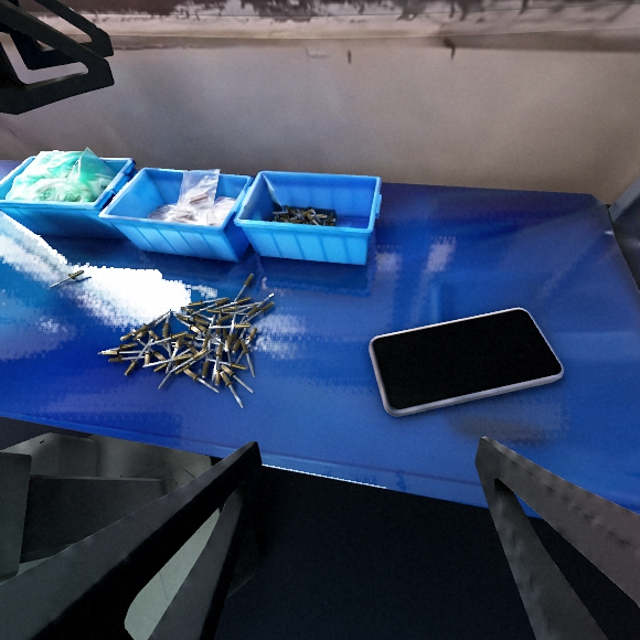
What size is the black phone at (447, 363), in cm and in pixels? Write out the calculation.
Actual size ≈ 16.6 cm
Opposite edges: (376, 379), (547, 341)
Apparent size = √((547 − 376)² + (379 − 341)²) = 175 px
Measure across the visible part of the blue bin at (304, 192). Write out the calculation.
Actual size ≈ 14.9 cm
Opposite edges: (239, 209), (374, 221)
Apparent size = √((374 − 239)² + (221 − 209)²) = 136 px
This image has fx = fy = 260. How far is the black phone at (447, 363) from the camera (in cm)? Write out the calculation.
Depth = focal length × actual size / apparent size = 260 × 16.6 / 175 = 24.7 cm
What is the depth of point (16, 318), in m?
0.295
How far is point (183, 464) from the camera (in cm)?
68.9
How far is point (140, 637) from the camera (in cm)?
54.0
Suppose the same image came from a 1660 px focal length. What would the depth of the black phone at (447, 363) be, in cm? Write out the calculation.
Depth = focal length × actual size / apparent size = 1660 × 16.6 / 175 = 157.5 cm
